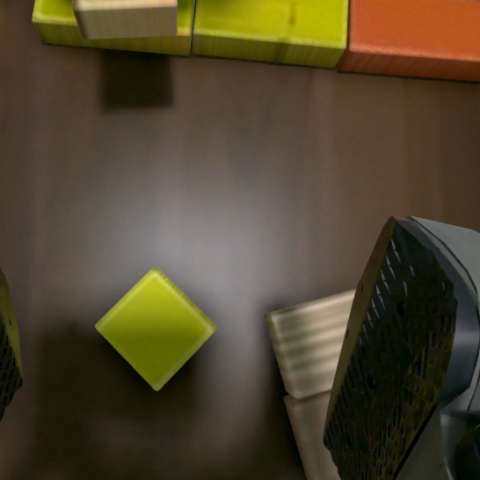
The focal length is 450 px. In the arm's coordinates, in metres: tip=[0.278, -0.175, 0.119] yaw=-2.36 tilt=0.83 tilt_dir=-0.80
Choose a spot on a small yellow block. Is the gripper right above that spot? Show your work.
Small yellow block: at (165, 324)
Where the gripper would land: (182, 292)
Gap right in the image ≈ -0.006 m
Gap up in the image ≈ -0.012 m
Image right, in the arm's axes = (cos(yaw), sin(yaw)) = (cos(-2.36), sin(-2.36)) = (-0.710, -0.704)
Image up, in the arm's axes = (-sin(yaw), cos(yaw)) = (0.704, -0.710)
Move = gap right × image right + gap up × image up = -0.006 × (-0.710, -0.704) + (-0.012) × (0.704, -0.710) = (-0.004, 0.013) m
New position = tip + move = (0.278, -0.175) + (-0.004, 0.013) = (0.274, -0.162) m
Distance to move = √((-0.004)² + 0.013²) = 0.014 m
Lined up (within 0.02 m)? 0.014 < 0.02, so yes
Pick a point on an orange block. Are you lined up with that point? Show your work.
Orange block: at (403, 33)
Where the gripper would land: (182, 292)
Gap right in the image ≈ 0.084 m
Gap up in the image ≈ 0.098 m
Image right, in the arm's axes = (cos(yaw), sin(yaw)) = (cos(-2.36), sin(-2.36)) = (-0.710, -0.704)
Image up, in the arm's axes = (-sin(yaw), cos(yaw)) = (0.704, -0.710)
Move = gap right × image right + gap up × image up = 0.084 × (-0.710, -0.704) + 0.098 × (0.704, -0.710) = (0.009, -0.129) m
New position = tip + move = (0.278, -0.175) + (0.009, -0.129) = (0.287, -0.304) m
Distance to move = √(0.009² + (-0.129)²) = 0.129 m
Lined up (within 0.02 m)? 0.129 ≥ 0.02, so no
